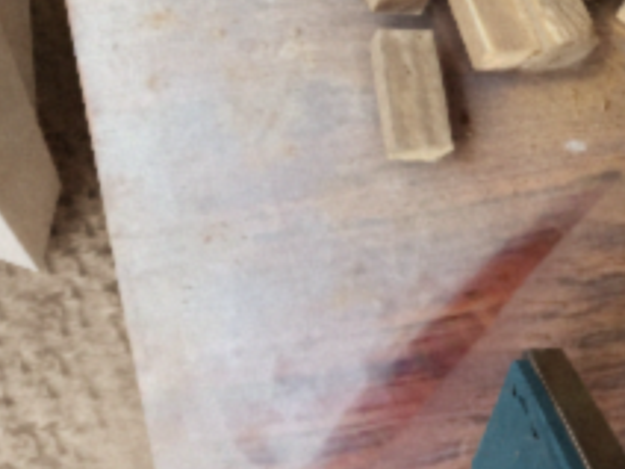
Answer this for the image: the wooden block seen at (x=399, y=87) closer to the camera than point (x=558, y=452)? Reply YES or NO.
NO.
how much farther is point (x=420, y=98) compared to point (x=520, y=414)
16.7 centimeters.
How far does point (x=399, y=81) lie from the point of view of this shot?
26.1 centimeters.
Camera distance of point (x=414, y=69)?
26.3 centimeters.
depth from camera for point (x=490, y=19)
27.4 centimeters.
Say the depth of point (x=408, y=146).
25.5 centimeters.
